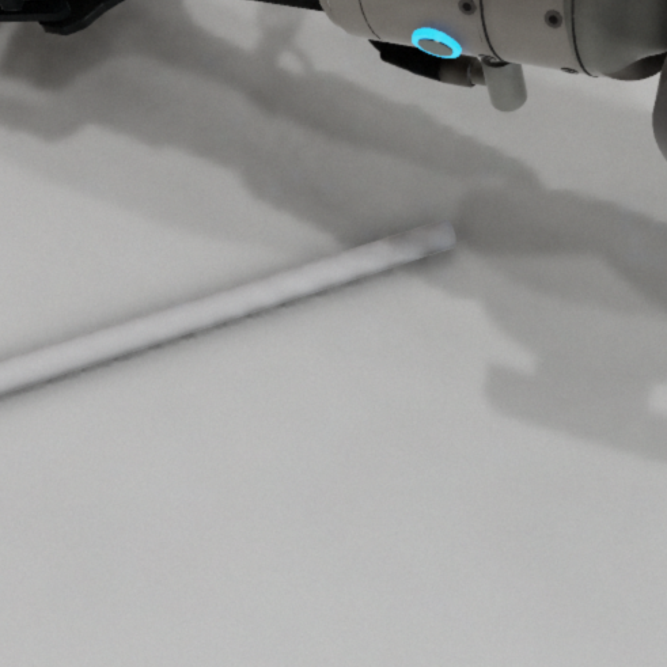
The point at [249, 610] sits 0.406 meters from the camera.
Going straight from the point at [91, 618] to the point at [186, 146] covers 0.160 meters.
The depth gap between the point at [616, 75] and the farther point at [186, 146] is 0.107 meters.
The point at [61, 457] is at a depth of 0.422 meters.
